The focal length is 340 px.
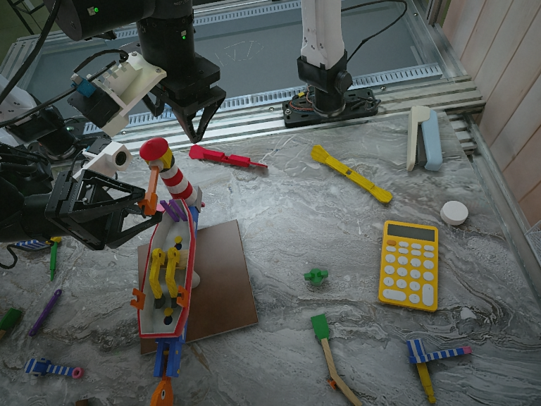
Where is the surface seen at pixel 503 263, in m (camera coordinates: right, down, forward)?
(0.368, 0.095, 0.537)

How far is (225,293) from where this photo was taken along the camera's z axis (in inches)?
22.03

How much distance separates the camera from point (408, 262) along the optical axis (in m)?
0.544

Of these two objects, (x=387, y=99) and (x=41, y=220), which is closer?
(x=41, y=220)

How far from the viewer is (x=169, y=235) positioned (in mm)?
539

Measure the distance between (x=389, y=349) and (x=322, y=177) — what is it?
0.321 m

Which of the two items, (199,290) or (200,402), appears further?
(199,290)

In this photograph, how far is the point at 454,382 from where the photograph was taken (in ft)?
1.525

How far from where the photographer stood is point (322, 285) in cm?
55.7

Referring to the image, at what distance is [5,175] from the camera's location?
1.409ft

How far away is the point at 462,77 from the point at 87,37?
75.6cm

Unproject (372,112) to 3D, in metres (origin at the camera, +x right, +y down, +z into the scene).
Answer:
(0.216, -0.192, 0.722)

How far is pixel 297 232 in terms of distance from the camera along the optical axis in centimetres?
61.1

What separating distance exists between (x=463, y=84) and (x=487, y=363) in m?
0.563

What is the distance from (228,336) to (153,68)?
398 millimetres

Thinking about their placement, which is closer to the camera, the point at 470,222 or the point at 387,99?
the point at 470,222

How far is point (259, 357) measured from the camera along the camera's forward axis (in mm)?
513
